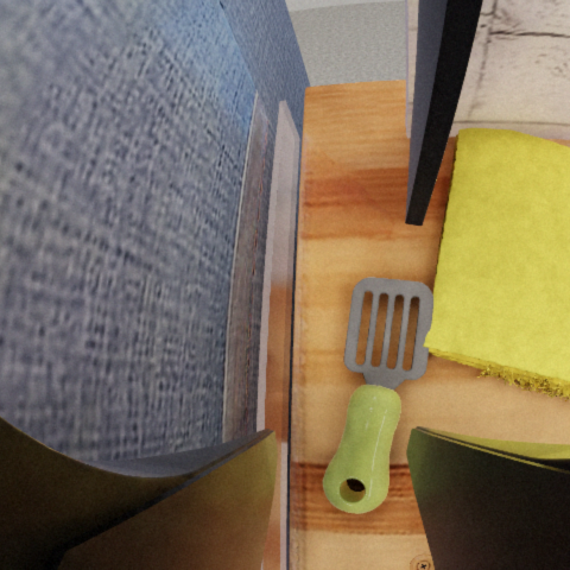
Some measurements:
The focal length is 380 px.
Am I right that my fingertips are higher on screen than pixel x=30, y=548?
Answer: yes
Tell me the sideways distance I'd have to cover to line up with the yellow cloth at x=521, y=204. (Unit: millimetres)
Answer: 78 millimetres to the right
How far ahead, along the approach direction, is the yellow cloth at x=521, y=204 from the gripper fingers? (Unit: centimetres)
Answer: 7.2 centimetres
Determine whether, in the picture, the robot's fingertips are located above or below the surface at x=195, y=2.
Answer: below
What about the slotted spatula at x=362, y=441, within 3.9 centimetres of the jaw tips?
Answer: yes
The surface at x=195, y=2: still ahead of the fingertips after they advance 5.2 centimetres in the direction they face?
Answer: yes
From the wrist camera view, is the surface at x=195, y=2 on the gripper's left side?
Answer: yes
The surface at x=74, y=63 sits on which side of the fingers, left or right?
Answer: left
